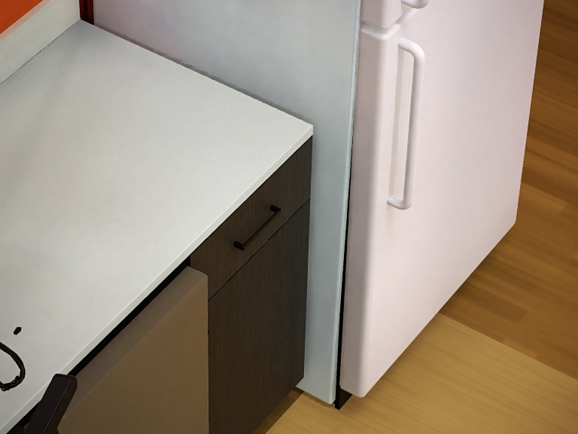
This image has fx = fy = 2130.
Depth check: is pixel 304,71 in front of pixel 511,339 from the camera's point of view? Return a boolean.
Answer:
True
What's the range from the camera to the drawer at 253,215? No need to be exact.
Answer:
~427 centimeters
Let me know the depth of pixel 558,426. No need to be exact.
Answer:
~490 centimeters
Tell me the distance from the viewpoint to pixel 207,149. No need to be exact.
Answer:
~428 centimeters
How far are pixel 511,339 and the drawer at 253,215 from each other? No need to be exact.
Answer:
~107 centimeters
